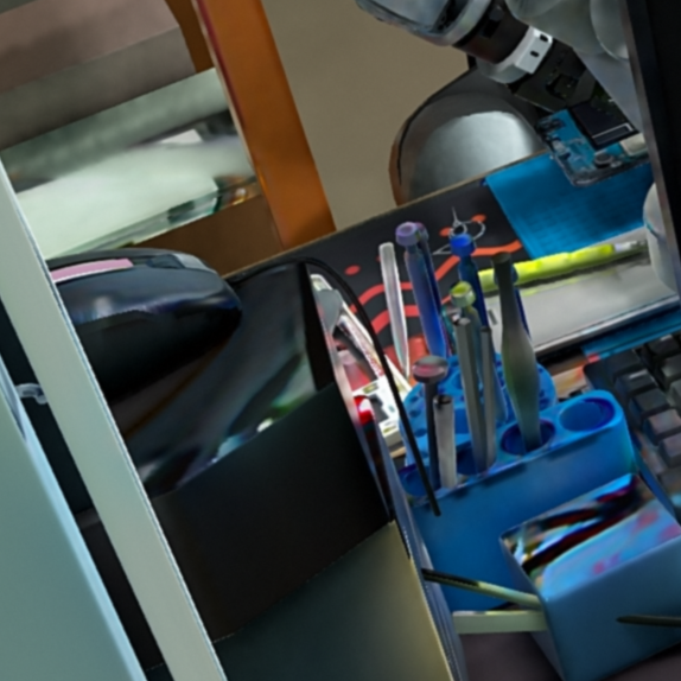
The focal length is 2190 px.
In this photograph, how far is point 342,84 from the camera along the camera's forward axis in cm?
295.4

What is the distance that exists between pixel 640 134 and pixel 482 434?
0.946 feet

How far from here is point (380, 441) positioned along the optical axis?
84.4cm

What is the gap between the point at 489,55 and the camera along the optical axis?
3.624ft

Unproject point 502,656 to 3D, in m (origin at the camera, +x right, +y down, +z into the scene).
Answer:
(0.069, 0.135, 0.932)

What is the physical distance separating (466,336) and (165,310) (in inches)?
6.35

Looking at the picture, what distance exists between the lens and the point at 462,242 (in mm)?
941

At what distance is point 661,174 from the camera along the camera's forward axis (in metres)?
0.834

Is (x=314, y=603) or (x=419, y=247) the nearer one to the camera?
(x=314, y=603)

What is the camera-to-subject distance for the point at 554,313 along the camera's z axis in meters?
1.101

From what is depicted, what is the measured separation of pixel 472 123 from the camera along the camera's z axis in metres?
1.334

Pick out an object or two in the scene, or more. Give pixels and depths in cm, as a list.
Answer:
- small blue box [622, 532]: 88.9 cm

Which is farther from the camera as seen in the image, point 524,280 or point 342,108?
point 342,108

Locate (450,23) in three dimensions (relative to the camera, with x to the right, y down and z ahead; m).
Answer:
(0.055, -0.160, 1.105)

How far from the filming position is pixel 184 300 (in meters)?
0.784

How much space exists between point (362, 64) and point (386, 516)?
7.340ft

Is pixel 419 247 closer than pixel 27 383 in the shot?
No

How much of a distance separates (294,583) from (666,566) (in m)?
0.182
